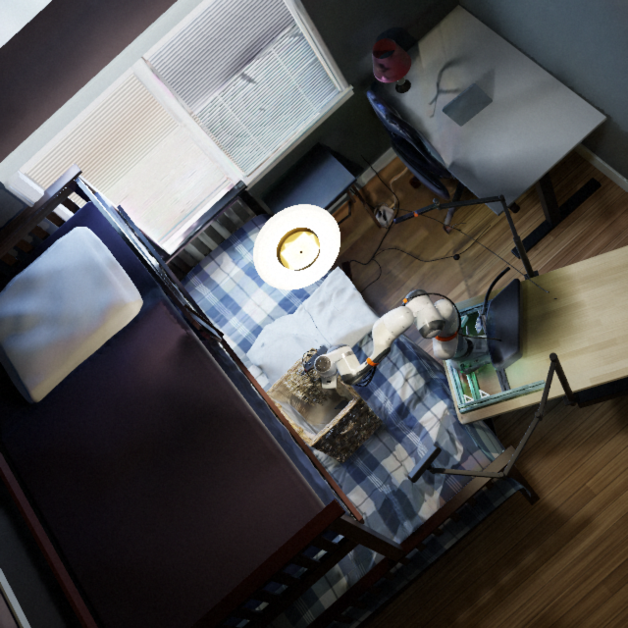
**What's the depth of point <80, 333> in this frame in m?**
4.20 m

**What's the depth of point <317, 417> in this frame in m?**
4.79 m

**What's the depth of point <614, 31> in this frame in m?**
4.09 m

